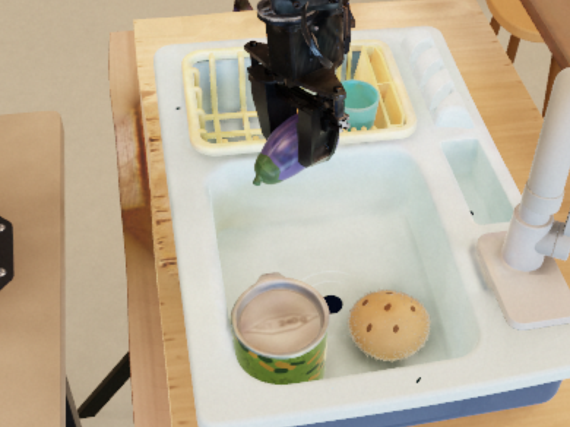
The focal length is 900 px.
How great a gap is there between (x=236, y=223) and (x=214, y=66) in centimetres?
14.5

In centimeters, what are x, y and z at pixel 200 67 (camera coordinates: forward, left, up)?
(78.9, 7.2, 12.6)

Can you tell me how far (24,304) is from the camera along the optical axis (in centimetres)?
73.0

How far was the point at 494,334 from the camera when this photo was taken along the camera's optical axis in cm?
58.1

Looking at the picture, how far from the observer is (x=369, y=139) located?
71.2 cm

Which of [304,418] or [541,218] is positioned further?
[541,218]

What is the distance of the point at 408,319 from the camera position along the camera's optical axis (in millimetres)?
626

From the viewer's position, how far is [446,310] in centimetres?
64.7

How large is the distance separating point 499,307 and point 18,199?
0.44m

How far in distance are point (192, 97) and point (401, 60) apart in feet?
0.62

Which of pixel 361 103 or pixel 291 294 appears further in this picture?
pixel 361 103

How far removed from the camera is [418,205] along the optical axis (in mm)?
701

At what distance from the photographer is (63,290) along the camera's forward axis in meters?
0.76

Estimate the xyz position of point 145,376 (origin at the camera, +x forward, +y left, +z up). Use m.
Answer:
(0.674, 0.102, -0.120)

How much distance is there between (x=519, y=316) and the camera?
58.3 cm

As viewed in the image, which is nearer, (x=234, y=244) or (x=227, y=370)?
(x=227, y=370)

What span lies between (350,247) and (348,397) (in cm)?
18.6
